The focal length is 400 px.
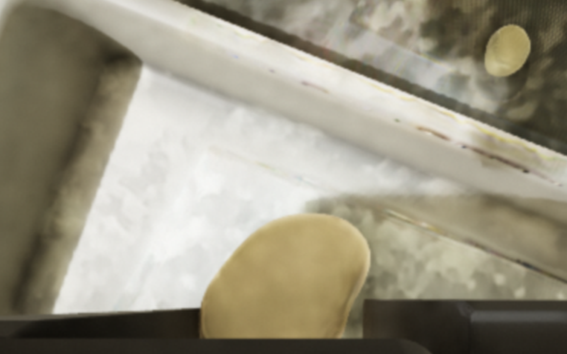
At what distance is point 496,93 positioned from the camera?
13.2cm

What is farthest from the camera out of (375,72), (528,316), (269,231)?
(375,72)

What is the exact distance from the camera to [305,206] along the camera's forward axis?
0.138m

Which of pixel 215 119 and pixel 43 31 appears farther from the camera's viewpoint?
pixel 215 119

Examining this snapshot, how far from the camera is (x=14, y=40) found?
10.7 centimetres

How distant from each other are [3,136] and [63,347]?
0.090 meters

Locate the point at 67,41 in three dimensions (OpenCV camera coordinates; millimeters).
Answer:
(-63, -40, 122)

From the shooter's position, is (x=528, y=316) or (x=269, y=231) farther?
(x=269, y=231)

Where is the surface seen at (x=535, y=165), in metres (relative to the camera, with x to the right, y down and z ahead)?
(0.062, -0.003, 0.095)

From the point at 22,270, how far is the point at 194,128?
2.97 inches

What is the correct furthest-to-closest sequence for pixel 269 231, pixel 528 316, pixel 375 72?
pixel 375 72 → pixel 269 231 → pixel 528 316

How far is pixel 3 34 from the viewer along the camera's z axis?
0.341ft

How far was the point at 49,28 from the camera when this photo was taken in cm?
11.4

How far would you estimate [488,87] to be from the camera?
5.21 inches

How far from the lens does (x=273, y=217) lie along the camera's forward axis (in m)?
0.139

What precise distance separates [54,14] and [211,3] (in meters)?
0.047

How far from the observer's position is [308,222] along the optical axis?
111 mm

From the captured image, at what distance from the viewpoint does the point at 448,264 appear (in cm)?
13.6

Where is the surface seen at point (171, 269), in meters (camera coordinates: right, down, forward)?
(-0.038, 0.032, 0.143)

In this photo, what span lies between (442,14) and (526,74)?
0.115ft

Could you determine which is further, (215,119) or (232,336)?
(215,119)

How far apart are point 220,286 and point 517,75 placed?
0.118m

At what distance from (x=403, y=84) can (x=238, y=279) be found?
83 millimetres
